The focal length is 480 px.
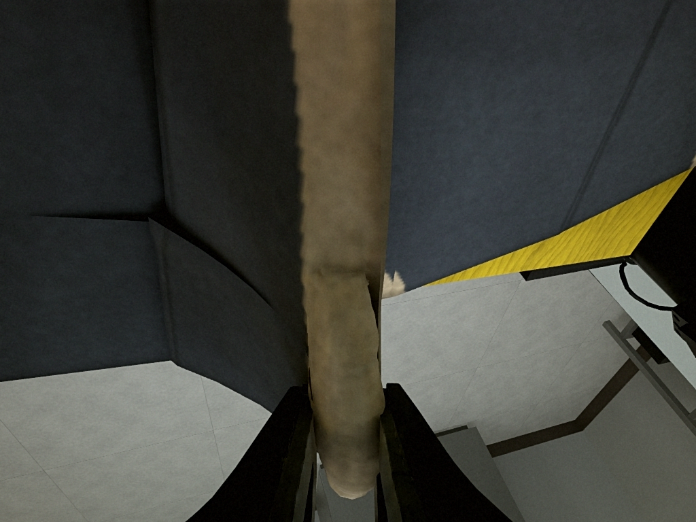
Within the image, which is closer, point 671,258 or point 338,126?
point 338,126

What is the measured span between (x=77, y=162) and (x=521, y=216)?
0.499ft

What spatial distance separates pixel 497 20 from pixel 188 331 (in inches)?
4.64

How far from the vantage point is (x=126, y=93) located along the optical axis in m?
0.10

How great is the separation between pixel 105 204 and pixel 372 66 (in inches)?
3.10

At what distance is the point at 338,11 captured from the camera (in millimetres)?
67

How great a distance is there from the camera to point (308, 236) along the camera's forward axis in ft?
0.26

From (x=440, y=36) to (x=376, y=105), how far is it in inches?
2.73

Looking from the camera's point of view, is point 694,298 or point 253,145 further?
point 694,298

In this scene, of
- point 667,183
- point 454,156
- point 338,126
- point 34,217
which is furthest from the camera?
point 667,183

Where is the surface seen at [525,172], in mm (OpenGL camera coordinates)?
(64, 32, -171)

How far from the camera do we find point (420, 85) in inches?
5.27

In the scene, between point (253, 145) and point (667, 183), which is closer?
point (253, 145)

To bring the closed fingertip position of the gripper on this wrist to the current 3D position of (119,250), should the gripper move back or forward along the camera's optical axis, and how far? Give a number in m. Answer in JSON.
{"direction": "forward", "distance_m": 0.023}

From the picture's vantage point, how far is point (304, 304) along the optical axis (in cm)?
8.6

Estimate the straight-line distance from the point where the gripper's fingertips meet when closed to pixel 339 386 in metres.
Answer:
0.02

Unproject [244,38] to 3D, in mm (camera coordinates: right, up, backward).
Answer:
(-17, 36, -78)

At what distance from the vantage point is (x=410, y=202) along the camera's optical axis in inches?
6.48

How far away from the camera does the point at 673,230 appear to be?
314mm

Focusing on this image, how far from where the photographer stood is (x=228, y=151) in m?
0.09

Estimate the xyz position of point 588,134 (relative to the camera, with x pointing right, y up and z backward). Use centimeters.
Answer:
(8.4, 4.4, -16.7)

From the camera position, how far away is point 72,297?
13.0 cm

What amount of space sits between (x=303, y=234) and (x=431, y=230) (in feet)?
0.34

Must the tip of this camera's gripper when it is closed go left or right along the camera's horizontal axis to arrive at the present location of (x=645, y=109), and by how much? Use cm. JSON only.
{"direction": "right", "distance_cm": 10.4}

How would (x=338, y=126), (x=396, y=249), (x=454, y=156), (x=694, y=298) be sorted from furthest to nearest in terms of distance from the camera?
(x=694, y=298) > (x=396, y=249) > (x=454, y=156) > (x=338, y=126)

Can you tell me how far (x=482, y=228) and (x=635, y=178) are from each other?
67 mm

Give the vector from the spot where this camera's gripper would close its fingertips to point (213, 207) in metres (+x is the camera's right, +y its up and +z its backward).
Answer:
(-0.028, 0.041, -0.006)
